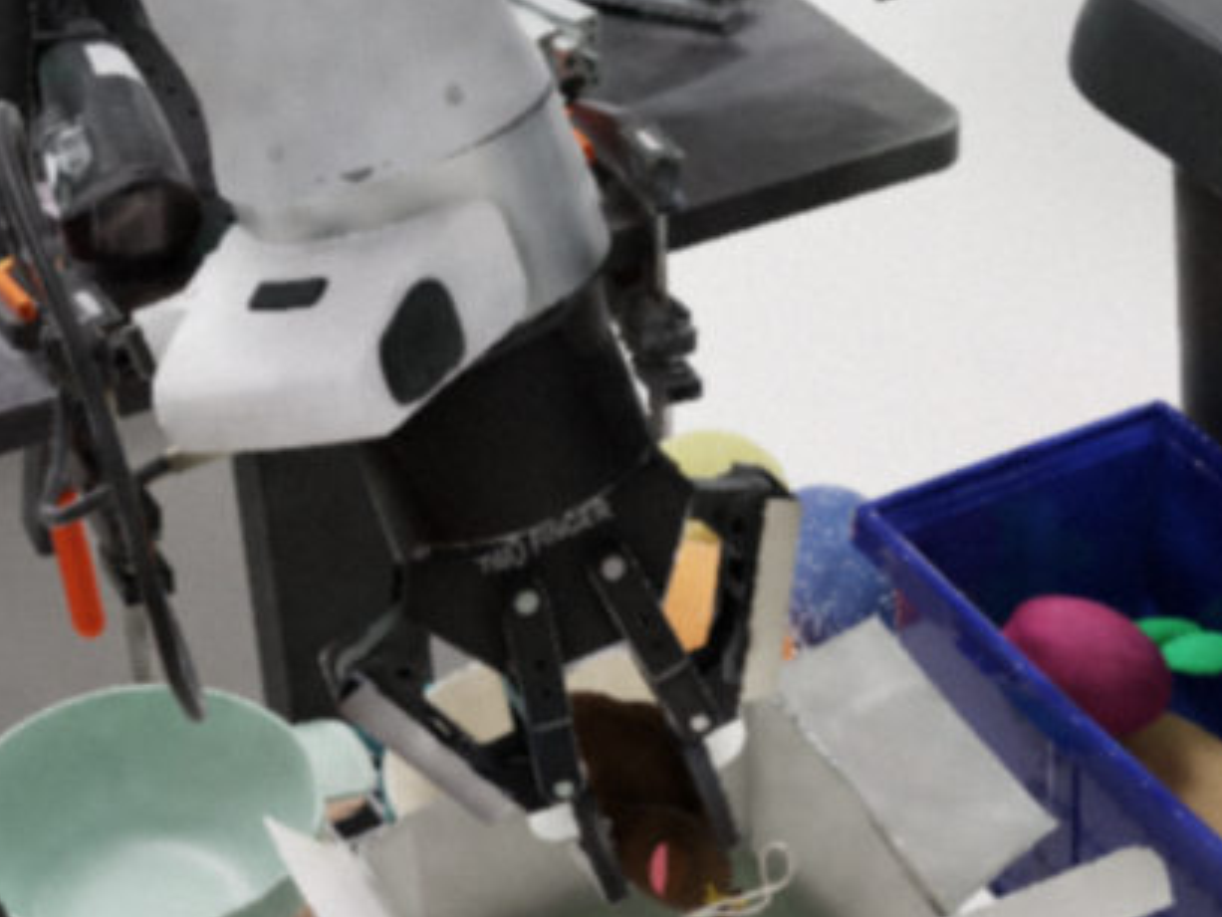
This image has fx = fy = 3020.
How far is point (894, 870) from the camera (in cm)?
89.2
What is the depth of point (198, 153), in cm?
138.3
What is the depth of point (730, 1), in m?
1.537
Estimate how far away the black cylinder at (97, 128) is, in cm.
130.8
